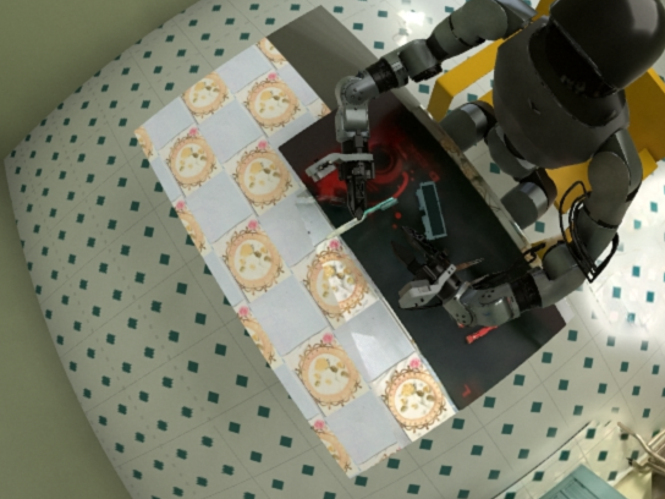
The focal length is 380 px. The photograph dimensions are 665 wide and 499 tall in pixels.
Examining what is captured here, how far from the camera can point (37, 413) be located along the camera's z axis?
3.940 ft

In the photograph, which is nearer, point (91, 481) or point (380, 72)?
point (380, 72)

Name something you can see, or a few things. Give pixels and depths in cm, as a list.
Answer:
- blue circuit board [430, 209]: 78.8 cm

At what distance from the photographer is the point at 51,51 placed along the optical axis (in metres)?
1.416

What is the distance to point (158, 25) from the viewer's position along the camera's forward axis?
1.739 metres

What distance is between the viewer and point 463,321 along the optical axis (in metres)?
0.616

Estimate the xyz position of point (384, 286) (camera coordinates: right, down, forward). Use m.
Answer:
(0.107, 0.076, 0.778)

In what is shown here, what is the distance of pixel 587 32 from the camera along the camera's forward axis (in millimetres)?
250

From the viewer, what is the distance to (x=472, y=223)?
2.561 feet

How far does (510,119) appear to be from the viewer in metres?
0.566

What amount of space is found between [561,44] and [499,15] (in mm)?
156

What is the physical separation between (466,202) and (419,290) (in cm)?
29.4

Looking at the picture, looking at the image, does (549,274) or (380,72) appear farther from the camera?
(380,72)

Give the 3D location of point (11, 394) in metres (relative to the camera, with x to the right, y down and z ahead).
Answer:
(-1.331, 0.614, 1.120)

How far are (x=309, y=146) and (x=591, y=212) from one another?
587mm

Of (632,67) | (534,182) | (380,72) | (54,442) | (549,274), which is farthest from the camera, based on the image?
(54,442)

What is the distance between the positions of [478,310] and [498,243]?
247 mm

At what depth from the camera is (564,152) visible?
0.469 meters
